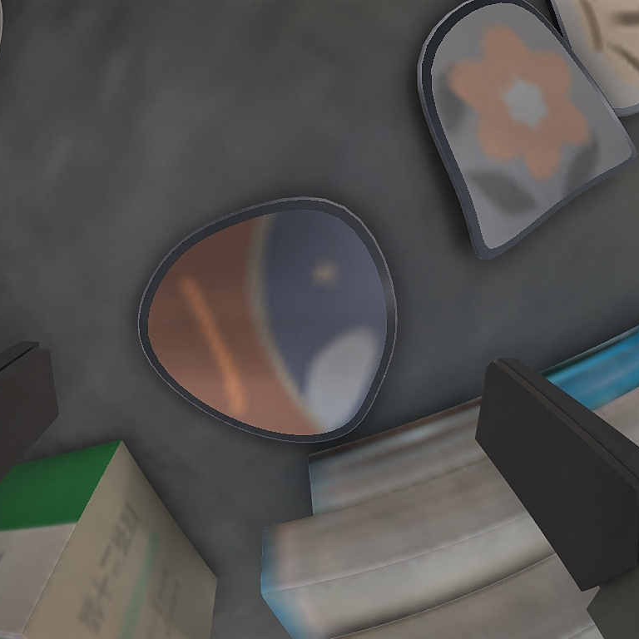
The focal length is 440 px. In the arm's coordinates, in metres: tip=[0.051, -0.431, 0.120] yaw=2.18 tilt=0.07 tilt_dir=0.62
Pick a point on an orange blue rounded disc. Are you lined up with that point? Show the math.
Orange blue rounded disc: pixel (229, 322)
Spot straight below the gripper: (269, 319)
Error right in the image ≈ -0.011 m
Error up in the image ≈ -0.002 m
Image right, in the arm's axes = (cos(yaw), sin(yaw)) = (cos(2.18), sin(2.18)) = (-0.572, 0.820)
Image up, in the arm's axes = (-sin(yaw), cos(yaw)) = (-0.820, -0.572)
Move = error right × image right + error up × image up = -0.011 × (-0.572, 0.820) + (-0.002) × (-0.820, -0.572) = (0.008, -0.008) m
Goal = tip + move = (0.051, -0.431) + (0.008, -0.008) = (0.059, -0.439) m
Length of the move = √(0.008² + (-0.008)²) = 0.011 m
Lined up (within 0.02 m)? 0.011 < 0.02, so yes
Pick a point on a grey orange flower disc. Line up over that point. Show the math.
Grey orange flower disc: pixel (545, 106)
Spot straight below the gripper: (269, 319)
Error right in the image ≈ 0.071 m
Error up in the image ≈ 0.061 m
Image right, in the arm's axes = (cos(yaw), sin(yaw)) = (cos(2.18), sin(2.18)) = (-0.572, 0.820)
Image up, in the arm's axes = (-sin(yaw), cos(yaw)) = (-0.820, -0.572)
Move = error right × image right + error up × image up = 0.071 × (-0.572, 0.820) + 0.061 × (-0.820, -0.572) = (-0.091, 0.023) m
Goal = tip + move = (0.051, -0.431) + (-0.091, 0.023) = (-0.040, -0.408) m
Length of the move = √((-0.091)² + 0.023²) = 0.094 m
Lined up before the move (within 0.02 m)? 0.094 ≥ 0.02, so no
